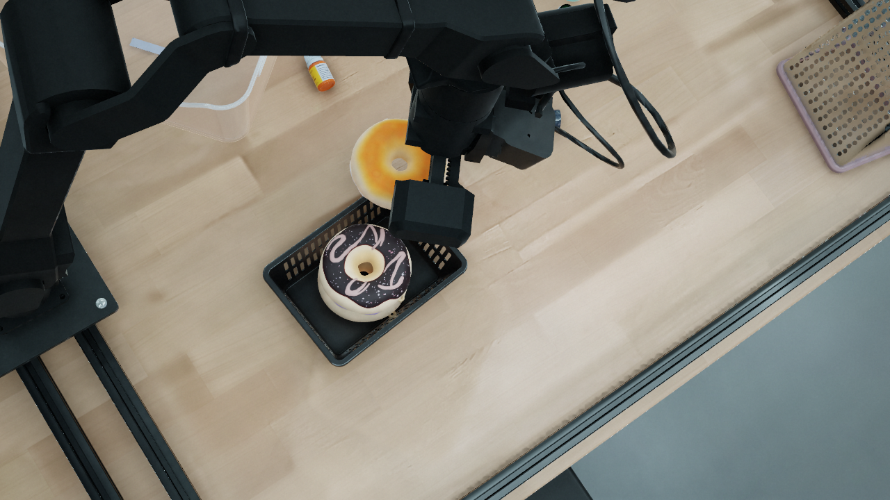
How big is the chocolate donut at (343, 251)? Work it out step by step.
Actual span ~ 8.1 cm
Edges: (319, 269), (411, 269)
Span in the image = 411 - 319 = 92 px
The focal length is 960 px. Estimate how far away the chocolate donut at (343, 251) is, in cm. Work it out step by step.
Distance = focal length * actual span / span in the image = 960 * 8.1 / 92 = 84.5 cm
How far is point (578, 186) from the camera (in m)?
0.965
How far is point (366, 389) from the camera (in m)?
0.874
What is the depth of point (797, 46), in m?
1.055
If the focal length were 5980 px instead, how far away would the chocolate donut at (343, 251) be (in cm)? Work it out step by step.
Distance = focal length * actual span / span in the image = 5980 * 8.1 / 92 = 526.5 cm
